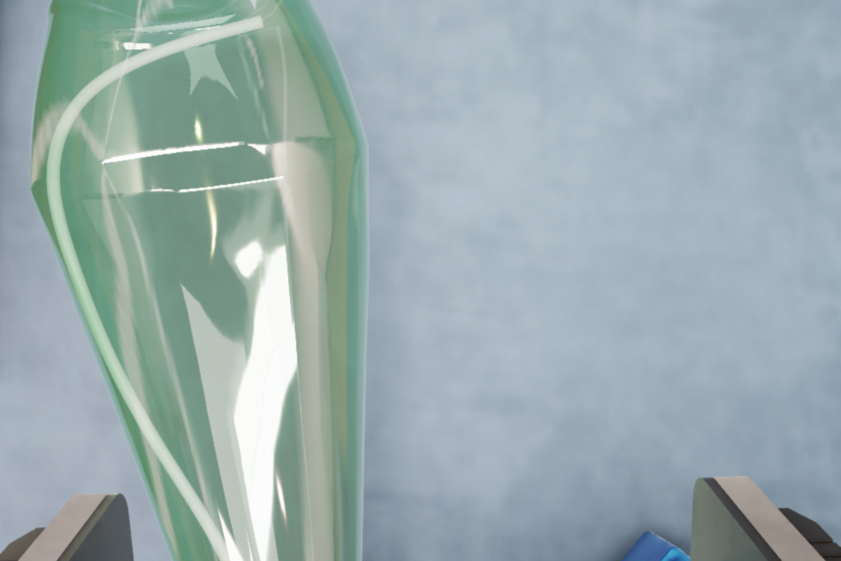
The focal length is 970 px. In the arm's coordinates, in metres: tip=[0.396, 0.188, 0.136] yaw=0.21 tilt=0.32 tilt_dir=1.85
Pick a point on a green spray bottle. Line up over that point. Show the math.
Green spray bottle: at (159, 152)
Going straight down, the gripper lands at: (425, 463)
Error right in the image ≈ -0.063 m
Error up in the image ≈ 0.086 m
Image right, in the arm's axes = (cos(yaw), sin(yaw)) = (cos(0.21), sin(0.21)) = (0.978, 0.208)
Image up, in the arm's axes = (-sin(yaw), cos(yaw)) = (-0.208, 0.978)
Move = error right * image right + error up * image up = -0.063 * (0.978, 0.208) + 0.086 * (-0.208, 0.978) = (-0.080, 0.071) m
Goal = tip + move = (0.396, 0.188) + (-0.080, 0.071) = (0.316, 0.259) m
Distance to move = sqrt((-0.080)^2 + 0.071^2) = 0.107 m
Lined up before moving (within 0.02 m)? 0.107 >= 0.02, so no
